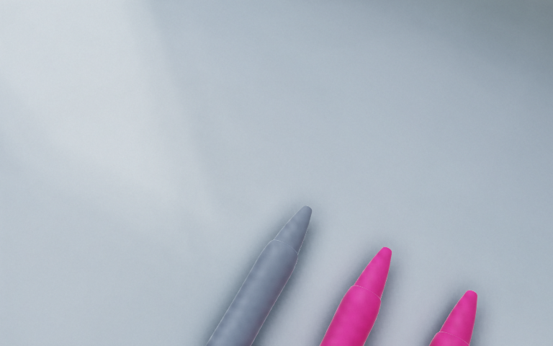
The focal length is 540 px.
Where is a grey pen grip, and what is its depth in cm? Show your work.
Pixel: (235, 333)
Opposite edges: (249, 271), (282, 291)
Apparent size = sqrt((282 - 249)^2 + (291 - 271)^2) = 39 px
True size ≈ 1.2 cm
Depth = focal length * true size / apparent size = 540 * 1.2 / 39 = 16.6 cm
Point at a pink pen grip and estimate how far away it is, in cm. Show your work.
Pixel: (364, 313)
Opposite edges: (346, 293), (379, 308)
Apparent size = sqrt((379 - 346)^2 + (308 - 293)^2) = 36 px
True size ≈ 1.1 cm
Depth = focal length * true size / apparent size = 540 * 1.1 / 36 = 16.5 cm
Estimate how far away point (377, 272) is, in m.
0.167
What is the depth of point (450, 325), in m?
0.161
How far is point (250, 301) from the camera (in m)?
0.159
